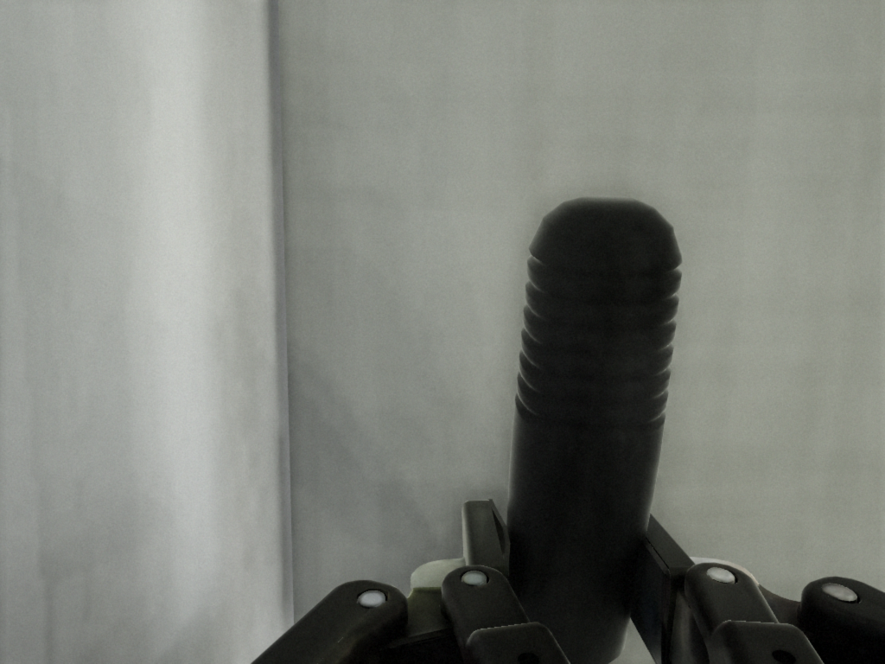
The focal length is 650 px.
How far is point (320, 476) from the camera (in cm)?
18.1
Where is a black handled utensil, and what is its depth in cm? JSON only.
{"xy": [606, 440], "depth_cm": 12.5}
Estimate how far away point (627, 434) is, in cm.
12.4
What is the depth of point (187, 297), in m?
0.113
